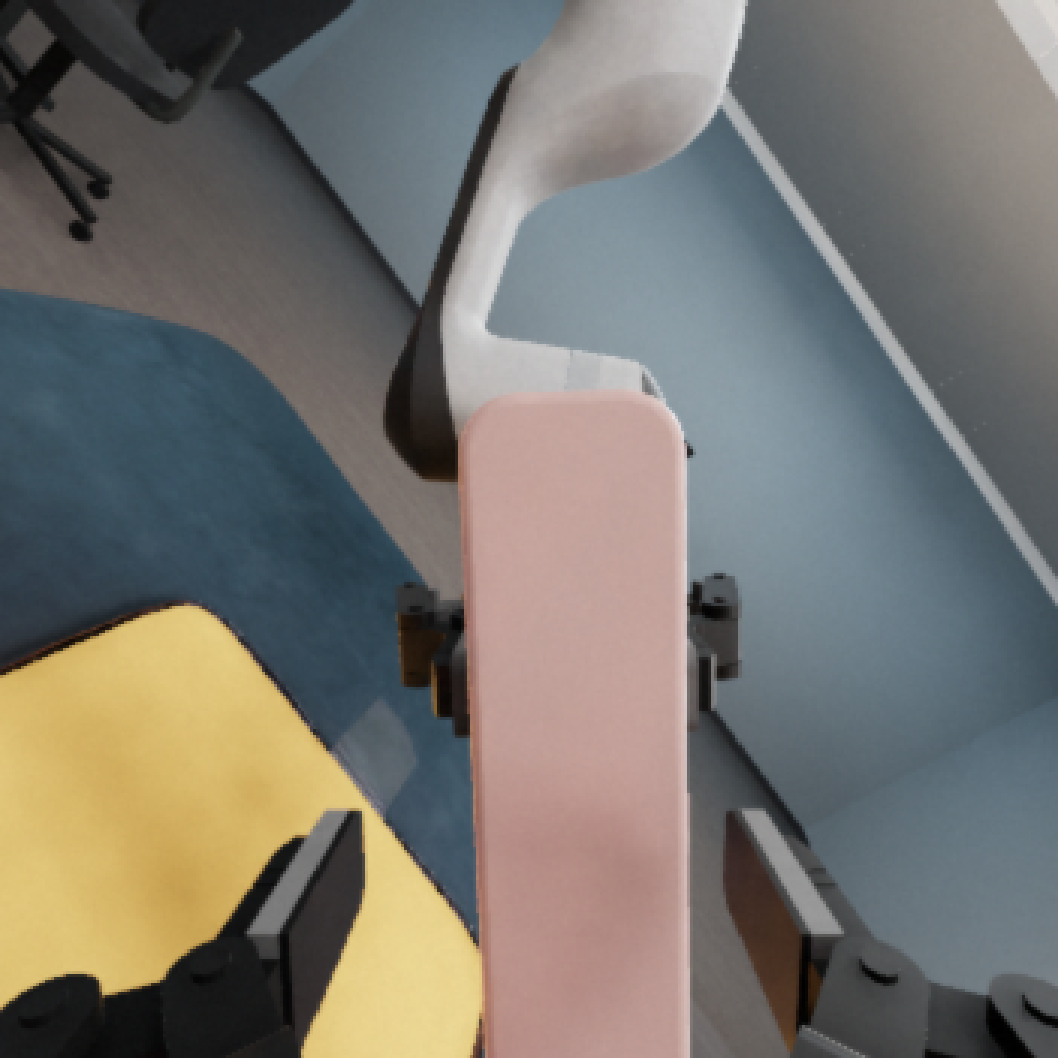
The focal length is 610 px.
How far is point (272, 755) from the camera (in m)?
0.33
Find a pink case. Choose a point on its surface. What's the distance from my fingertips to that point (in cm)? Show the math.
Where the fingertips would meet: at (544, 841), depth ≈ 13.4 cm
Pink case: at (553, 519), depth ≈ 13.6 cm
Forward = object depth - fingertip depth = 13.6 - 13.4 = 0.2 cm
Right of the fingertips ≈ 0.2 cm
Down from the fingertips ≈ -7.0 cm
Total distance = sqrt(forward^2 + right^2 + down^2) = sqrt(0.2^2 + 0.2^2 + (-7.0)^2) = 7.0 cm
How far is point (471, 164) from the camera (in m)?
0.37
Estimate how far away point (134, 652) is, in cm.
29.6
